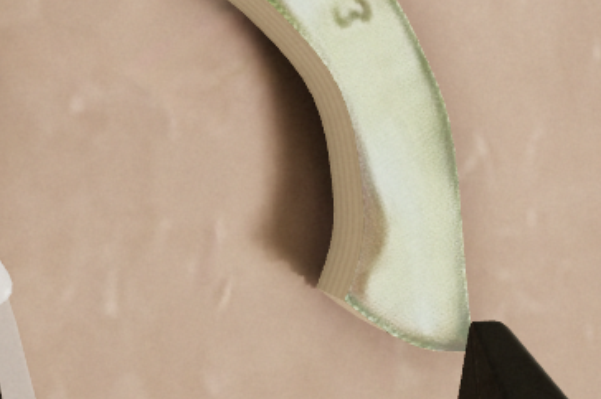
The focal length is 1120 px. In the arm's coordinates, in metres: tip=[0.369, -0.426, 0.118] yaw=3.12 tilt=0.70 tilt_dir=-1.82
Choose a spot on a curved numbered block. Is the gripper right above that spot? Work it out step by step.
Curved numbered block: pixel (400, 246)
Where the gripper would land: (150, 270)
Error right in the image ~ 0.040 m
Error up in the image ~ 0.006 m
Image right, in the arm's axes = (cos(yaw), sin(yaw)) = (cos(3.12), sin(3.12)) = (-1.000, 0.022)
Image up, in the arm's axes = (-sin(yaw), cos(yaw)) = (-0.022, -1.000)
Move = error right * image right + error up * image up = 0.040 * (-1.000, 0.022) + 0.006 * (-0.022, -1.000) = (-0.040, -0.005) m
Goal = tip + move = (0.369, -0.426) + (-0.040, -0.005) = (0.329, -0.431) m
Distance to move = sqrt((-0.040)**2 + (-0.005)**2) = 0.040 m
Lined up (within 0.02 m)? 0.040 >= 0.02, so no
